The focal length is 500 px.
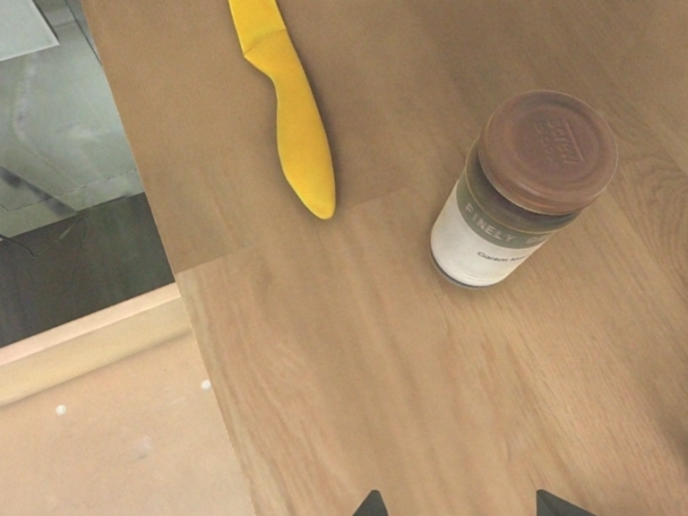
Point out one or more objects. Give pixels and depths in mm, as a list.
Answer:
- yellow knife [299, 145]: 280 mm

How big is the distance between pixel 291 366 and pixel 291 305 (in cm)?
3.2

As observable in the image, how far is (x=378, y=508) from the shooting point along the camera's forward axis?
0.409 feet

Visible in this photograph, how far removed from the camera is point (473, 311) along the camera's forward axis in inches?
10.52

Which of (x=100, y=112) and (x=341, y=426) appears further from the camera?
(x=100, y=112)

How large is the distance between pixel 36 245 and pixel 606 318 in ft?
4.42

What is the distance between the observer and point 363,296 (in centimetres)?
26.7

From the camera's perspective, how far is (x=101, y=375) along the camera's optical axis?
43.3cm

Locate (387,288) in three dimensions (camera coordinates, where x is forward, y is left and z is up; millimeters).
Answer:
(270, -24, -16)

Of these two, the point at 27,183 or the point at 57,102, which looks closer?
the point at 57,102

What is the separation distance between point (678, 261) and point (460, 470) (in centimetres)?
17.5

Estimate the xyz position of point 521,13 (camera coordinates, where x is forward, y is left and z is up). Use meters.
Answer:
(0.347, -0.124, 0.171)

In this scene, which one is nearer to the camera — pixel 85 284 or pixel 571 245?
pixel 571 245

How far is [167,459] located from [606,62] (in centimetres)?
44.8

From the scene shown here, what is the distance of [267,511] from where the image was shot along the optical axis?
0.23 meters

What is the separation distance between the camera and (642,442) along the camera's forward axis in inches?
9.73

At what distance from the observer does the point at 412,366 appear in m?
0.26

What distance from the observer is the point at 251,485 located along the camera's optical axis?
0.23 metres
